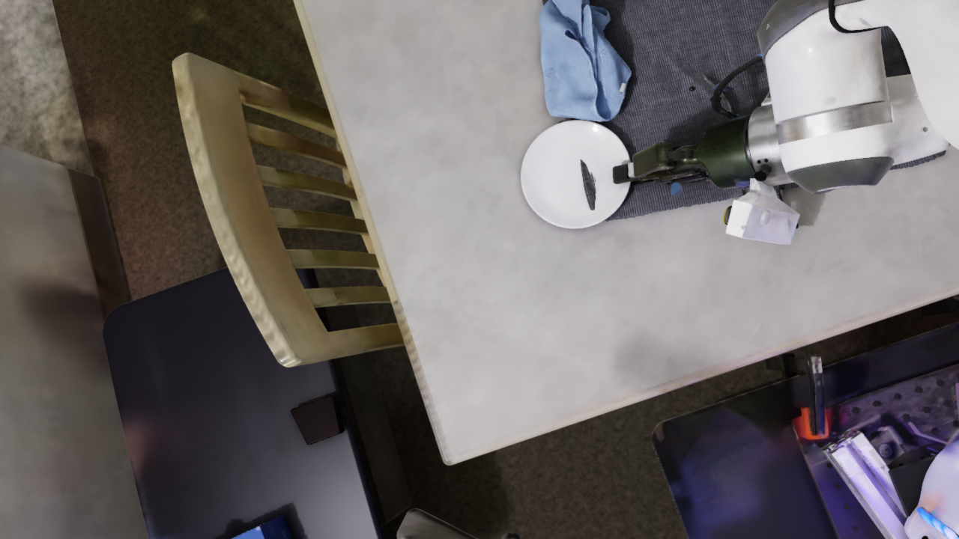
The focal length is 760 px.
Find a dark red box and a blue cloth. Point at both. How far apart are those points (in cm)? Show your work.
Dark red box: at (325, 418), depth: about 129.4 cm
Blue cloth: at (586, 84), depth: about 95.8 cm
Offset across the image: about 62.6 cm
Depth offset = 129.4 - 95.8 = 33.6 cm
Straight-line distance = sqrt(offset across the image^2 + depth offset^2) = sqrt(62.6^2 + 33.6^2) = 71.0 cm
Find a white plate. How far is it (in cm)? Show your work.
Position in the image: (551, 195)
Opposite edges: (575, 119), (575, 228)
Span in the image = 228 - 119 = 109 px
True span: about 13.9 cm
Depth = focal length * true span / span in the image = 760 * 13.9 / 109 = 96.9 cm
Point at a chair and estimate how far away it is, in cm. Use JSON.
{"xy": [261, 279], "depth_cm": 90.7}
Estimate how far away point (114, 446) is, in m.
1.657
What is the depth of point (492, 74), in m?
1.016
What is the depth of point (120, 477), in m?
1.642
